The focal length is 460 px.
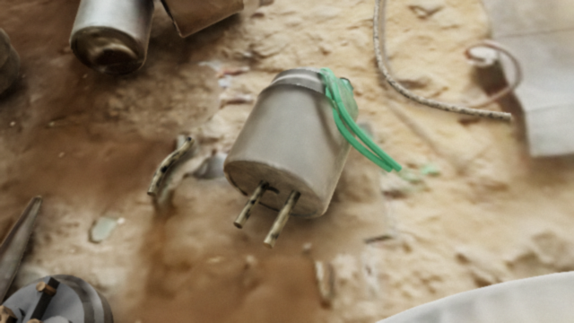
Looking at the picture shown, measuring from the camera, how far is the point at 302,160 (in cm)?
22.4

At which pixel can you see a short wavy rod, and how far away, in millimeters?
(182,152), 301 millimeters

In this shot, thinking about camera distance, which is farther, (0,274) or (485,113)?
(485,113)

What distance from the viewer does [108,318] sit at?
24.2cm

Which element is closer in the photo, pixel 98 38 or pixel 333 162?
pixel 333 162

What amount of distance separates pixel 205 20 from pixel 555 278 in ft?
0.951

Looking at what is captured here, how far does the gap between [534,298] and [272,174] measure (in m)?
0.135

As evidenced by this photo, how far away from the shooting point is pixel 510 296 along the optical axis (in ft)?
0.400

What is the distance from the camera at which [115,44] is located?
32.6 centimetres

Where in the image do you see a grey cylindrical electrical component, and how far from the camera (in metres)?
(281, 128), 0.230 metres

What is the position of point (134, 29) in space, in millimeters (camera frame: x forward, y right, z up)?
(323, -107, 93)

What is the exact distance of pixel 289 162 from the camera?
22.2 centimetres

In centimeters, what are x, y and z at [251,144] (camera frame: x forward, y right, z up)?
(22.9, -1.8, 0.8)

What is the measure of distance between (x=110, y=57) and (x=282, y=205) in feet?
0.588

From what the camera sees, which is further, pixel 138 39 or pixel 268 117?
pixel 138 39

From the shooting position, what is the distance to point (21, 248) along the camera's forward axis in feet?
0.882

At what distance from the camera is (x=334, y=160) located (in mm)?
237

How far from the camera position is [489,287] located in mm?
133
